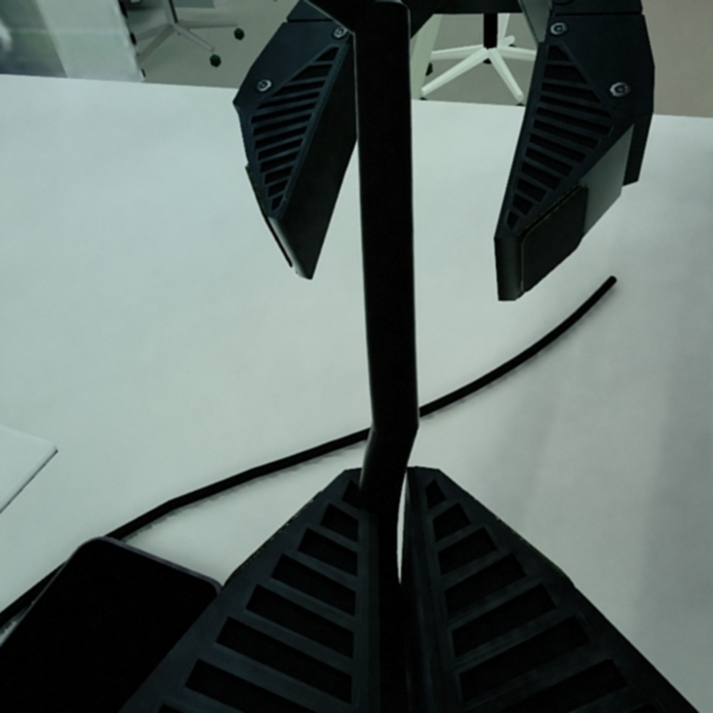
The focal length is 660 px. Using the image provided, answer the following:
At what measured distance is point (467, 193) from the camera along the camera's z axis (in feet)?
1.623

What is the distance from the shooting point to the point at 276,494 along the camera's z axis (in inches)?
12.43

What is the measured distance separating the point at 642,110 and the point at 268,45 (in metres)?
0.109

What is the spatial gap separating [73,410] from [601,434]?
28.5 centimetres

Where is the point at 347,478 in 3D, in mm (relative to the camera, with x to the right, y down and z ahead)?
(-1, 16, 85)

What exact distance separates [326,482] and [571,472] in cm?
11.5

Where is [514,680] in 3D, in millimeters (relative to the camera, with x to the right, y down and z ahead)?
(15, 31, 62)

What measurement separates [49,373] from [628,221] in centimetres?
38.6

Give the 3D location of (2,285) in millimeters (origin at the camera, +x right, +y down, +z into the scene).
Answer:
(-259, -52, 481)

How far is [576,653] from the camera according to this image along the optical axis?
64mm

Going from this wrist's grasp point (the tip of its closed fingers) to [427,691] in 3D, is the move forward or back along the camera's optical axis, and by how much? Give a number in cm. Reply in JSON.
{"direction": "back", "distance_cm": 2.8}

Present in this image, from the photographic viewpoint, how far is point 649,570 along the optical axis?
0.266 meters

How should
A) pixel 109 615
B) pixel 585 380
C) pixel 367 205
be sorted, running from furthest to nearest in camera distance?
pixel 585 380 > pixel 109 615 > pixel 367 205

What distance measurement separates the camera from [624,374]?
0.344 m

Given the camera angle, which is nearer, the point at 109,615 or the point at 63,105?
the point at 109,615

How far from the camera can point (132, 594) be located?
0.885 ft

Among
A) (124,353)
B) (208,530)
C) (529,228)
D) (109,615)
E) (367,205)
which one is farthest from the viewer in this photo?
(124,353)

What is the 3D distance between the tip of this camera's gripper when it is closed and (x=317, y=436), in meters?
0.248

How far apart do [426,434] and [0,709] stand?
0.686ft

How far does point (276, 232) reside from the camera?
17.0 cm

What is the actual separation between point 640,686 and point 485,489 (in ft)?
0.807

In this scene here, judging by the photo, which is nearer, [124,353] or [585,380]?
[585,380]

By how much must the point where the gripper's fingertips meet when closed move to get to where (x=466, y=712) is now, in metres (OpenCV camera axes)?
(0.005, 0.005, -0.034)

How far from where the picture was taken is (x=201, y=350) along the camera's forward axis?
400 millimetres

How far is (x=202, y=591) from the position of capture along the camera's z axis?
10.51 inches

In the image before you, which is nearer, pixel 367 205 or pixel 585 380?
pixel 367 205

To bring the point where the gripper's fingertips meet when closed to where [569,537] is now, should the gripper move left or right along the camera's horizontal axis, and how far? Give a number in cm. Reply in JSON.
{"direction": "right", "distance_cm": 8.6}
